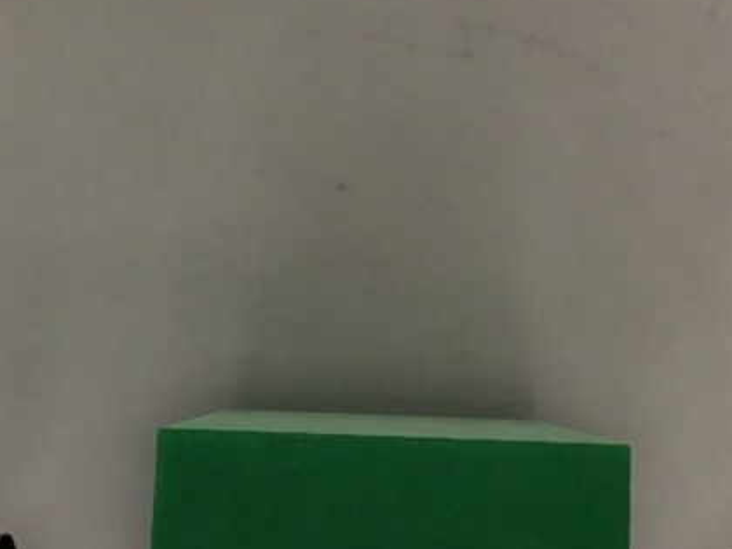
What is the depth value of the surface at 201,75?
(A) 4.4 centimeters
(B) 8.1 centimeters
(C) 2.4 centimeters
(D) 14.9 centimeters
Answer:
D
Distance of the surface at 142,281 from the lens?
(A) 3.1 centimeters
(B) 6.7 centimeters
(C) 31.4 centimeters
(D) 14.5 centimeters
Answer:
D
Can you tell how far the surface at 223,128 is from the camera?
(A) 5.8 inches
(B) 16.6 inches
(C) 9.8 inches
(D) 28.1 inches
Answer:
A
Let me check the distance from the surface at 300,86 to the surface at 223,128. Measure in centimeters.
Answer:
1.4 centimeters.
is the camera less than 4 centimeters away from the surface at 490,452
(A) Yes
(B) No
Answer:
B
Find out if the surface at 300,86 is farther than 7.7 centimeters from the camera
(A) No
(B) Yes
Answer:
B
